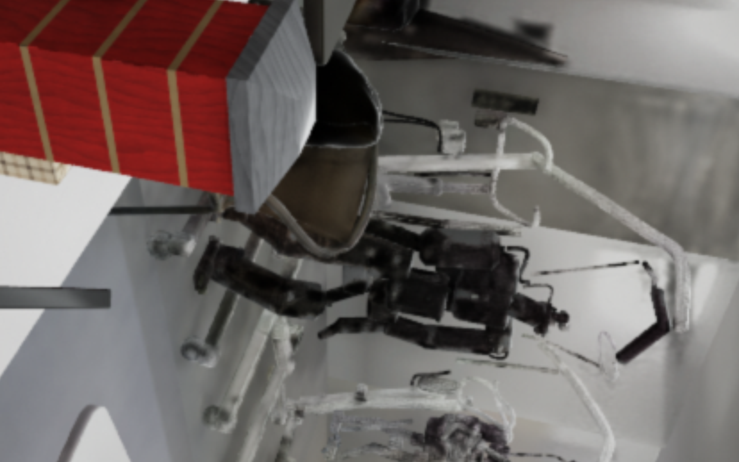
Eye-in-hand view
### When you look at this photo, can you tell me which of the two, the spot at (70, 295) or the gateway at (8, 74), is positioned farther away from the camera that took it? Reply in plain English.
Farther: the gateway at (8, 74)

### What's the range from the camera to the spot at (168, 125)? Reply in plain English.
It's about 272mm away.

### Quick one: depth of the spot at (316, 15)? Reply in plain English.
1695mm.

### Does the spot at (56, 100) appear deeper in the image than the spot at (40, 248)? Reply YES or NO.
NO

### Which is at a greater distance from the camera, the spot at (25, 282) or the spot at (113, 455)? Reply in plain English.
The spot at (113, 455) is further.

